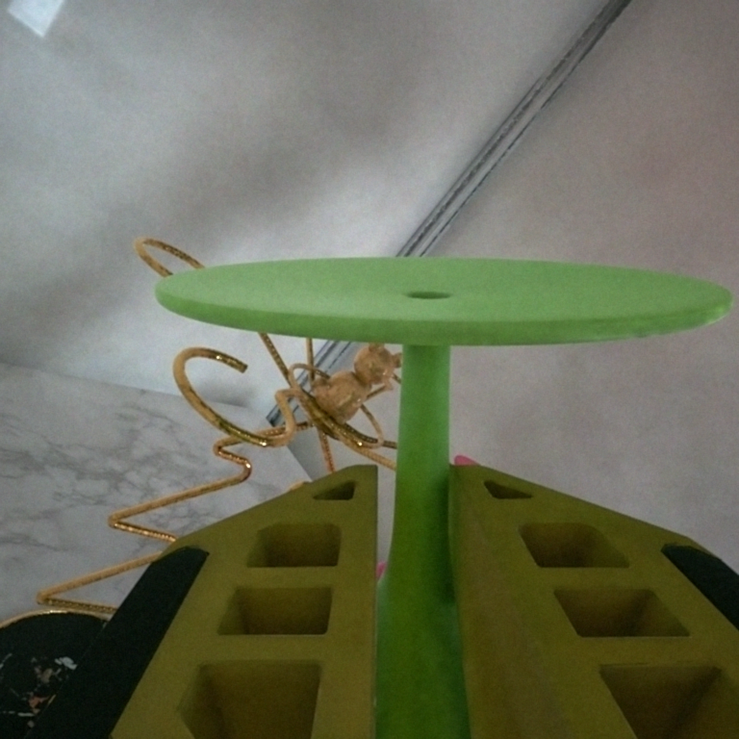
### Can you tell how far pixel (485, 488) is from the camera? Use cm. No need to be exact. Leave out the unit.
8

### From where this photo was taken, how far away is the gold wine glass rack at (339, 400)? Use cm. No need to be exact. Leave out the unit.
29

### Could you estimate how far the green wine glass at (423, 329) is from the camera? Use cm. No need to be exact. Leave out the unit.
4

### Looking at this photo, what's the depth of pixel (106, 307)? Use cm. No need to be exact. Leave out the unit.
65

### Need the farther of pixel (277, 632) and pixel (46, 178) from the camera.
pixel (46, 178)

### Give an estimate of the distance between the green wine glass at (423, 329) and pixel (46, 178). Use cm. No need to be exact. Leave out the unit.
59

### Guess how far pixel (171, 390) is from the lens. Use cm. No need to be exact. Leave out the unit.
81

